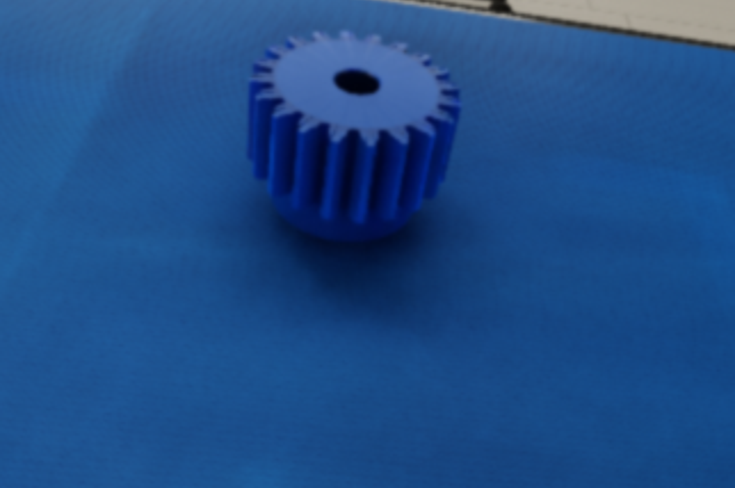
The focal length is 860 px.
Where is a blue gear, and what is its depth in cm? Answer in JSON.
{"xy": [357, 126], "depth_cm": 24.9}
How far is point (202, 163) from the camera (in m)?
0.303
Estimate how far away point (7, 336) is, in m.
0.236
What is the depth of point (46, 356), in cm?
23.3
